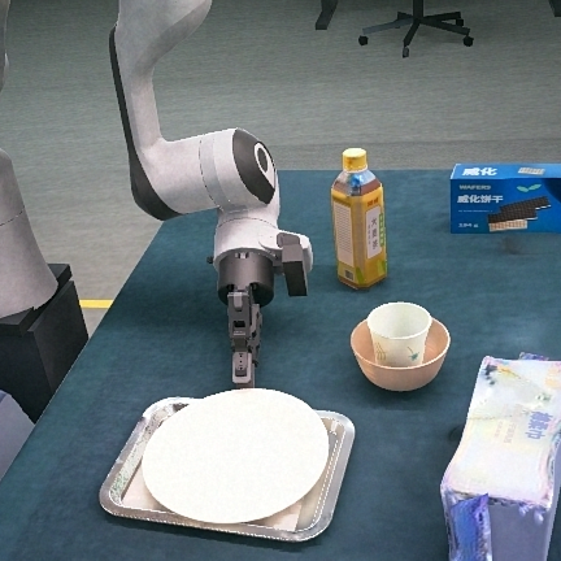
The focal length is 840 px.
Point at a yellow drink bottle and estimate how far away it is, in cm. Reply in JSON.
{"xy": [356, 234], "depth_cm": 117.1}
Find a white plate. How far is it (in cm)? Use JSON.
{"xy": [216, 473], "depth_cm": 92.6}
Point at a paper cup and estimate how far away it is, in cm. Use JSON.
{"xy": [407, 340], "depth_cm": 97.8}
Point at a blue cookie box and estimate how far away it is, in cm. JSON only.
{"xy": [472, 204], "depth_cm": 130.9}
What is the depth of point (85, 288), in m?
2.784
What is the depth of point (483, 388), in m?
0.860
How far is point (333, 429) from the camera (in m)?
0.974
